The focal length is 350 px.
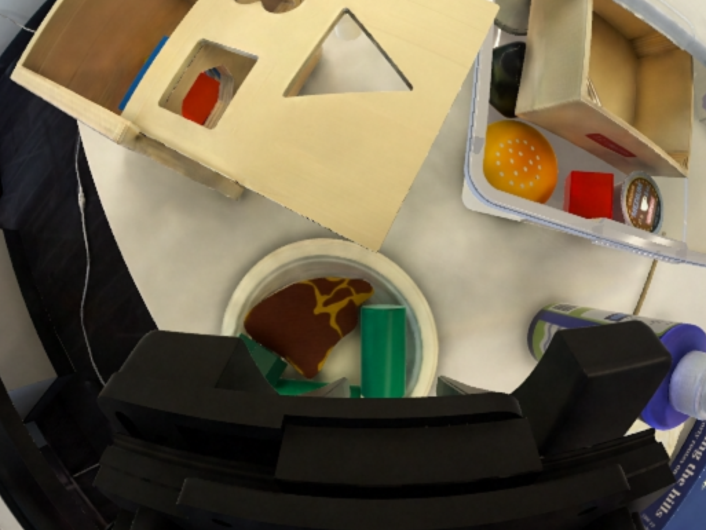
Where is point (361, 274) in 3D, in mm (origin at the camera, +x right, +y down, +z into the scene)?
(6, 7, 242)

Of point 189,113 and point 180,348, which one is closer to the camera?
point 180,348

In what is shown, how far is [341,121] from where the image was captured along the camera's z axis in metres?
0.12

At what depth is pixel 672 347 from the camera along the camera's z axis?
0.10m

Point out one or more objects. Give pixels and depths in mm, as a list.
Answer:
- toy steak [321, 313]: 237 mm
- wooden shape sorter [269, 152]: 122 mm
- white bin lid [697, 14]: 110 mm
- green block [376, 331]: 214 mm

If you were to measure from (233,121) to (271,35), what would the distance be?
4.2 cm

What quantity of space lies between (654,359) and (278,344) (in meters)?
0.23

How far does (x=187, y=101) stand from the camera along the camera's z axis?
18.4cm

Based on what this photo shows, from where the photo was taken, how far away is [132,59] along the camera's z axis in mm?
211

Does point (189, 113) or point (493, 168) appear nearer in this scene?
point (189, 113)

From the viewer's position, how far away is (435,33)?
0.12 meters

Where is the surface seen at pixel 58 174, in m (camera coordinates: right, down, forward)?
(-1.245, -0.348, 1.091)

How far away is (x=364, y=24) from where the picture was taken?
12.0cm

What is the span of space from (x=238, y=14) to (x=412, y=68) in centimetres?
8.2

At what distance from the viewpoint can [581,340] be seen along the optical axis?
0.04 metres

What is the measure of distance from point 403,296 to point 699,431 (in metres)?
0.36

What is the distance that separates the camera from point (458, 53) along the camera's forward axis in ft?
0.38

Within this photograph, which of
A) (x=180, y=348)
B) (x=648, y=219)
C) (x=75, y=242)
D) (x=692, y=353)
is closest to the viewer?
(x=180, y=348)
